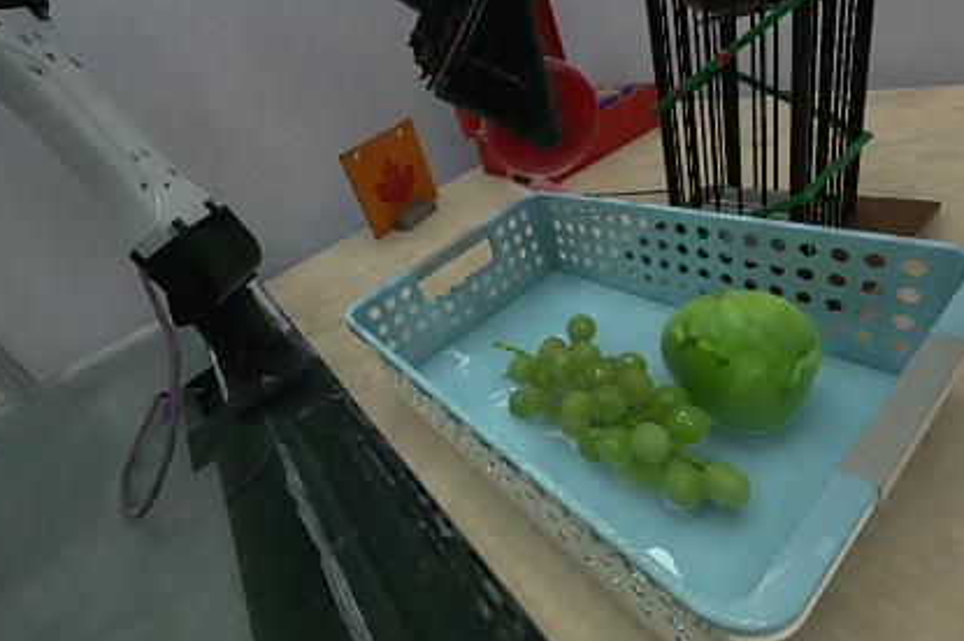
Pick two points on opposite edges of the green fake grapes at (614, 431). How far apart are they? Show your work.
Actual size ≈ 5.8 cm
Edge pixels: (594, 464), (648, 376)
Apparent size = √((648 - 594)² + (464 - 376)²) = 103 px
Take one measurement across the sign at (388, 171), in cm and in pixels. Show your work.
Actual size ≈ 11.3 cm
Edge pixels: (373, 137), (406, 208)
Apparent size = √((406 - 373)² + (208 - 137)²) = 78 px
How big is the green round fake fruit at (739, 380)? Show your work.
Actual size ≈ 7.2 cm
Edge pixels: (739, 290), (739, 433)
Apparent size = 433 - 290 = 143 px
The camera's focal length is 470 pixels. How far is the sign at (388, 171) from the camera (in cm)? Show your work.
Depth = focal length × actual size / apparent size = 470 × 11.3 / 78 = 68.1 cm
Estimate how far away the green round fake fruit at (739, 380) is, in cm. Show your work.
Depth = focal length × actual size / apparent size = 470 × 7.2 / 143 = 23.7 cm
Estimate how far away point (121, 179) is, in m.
0.375
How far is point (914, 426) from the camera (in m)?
0.150
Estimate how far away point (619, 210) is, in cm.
35.3
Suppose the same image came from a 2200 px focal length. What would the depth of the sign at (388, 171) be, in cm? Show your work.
Depth = focal length × actual size / apparent size = 2200 × 11.3 / 78 = 318.7 cm
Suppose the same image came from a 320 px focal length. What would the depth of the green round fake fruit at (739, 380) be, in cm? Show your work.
Depth = focal length × actual size / apparent size = 320 × 7.2 / 143 = 16.1 cm
